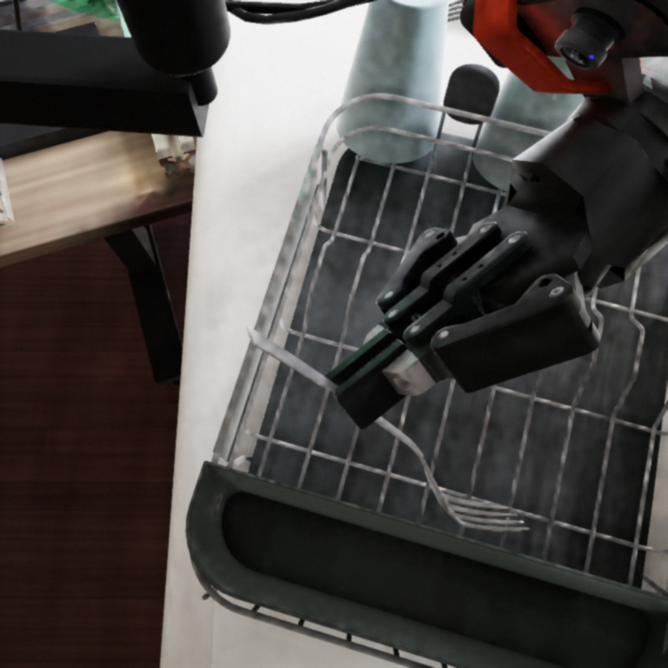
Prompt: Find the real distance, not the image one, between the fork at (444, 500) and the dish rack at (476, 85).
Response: Around 328 mm, point to point.

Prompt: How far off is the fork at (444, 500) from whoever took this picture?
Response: Its depth is about 336 mm.

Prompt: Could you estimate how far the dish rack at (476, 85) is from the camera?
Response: The camera is 521 mm from the dish rack at (476, 85).

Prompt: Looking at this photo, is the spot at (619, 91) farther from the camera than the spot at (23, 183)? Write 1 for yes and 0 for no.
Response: 0

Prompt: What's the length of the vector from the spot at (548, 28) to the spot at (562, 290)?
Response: About 113 mm, straight-line.

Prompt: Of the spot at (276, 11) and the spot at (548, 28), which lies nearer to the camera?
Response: The spot at (548, 28).

